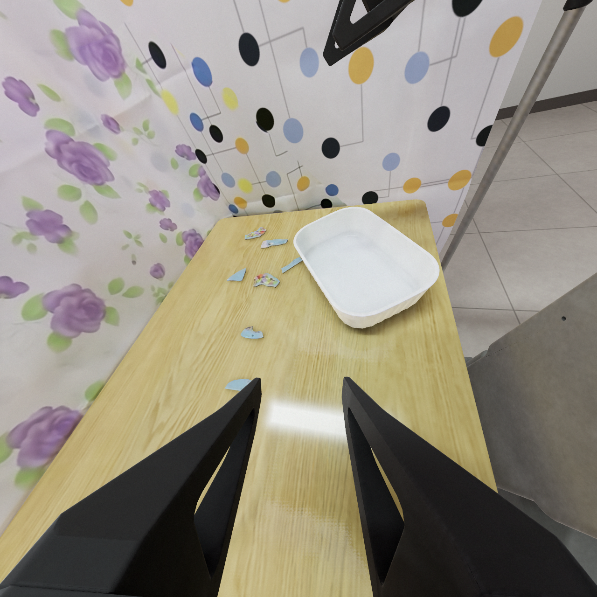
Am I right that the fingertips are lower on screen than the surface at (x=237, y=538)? No.
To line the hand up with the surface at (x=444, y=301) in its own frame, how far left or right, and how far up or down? Right by 0.227 m, then down by 0.027 m.
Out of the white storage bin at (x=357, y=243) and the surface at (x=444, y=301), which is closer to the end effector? The surface at (x=444, y=301).
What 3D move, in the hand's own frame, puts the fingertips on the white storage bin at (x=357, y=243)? Right by 0.116 m, then up by 0.054 m, then forward by 0.366 m.
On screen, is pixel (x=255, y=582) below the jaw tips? Yes.
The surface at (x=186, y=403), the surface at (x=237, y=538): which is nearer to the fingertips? The surface at (x=237, y=538).
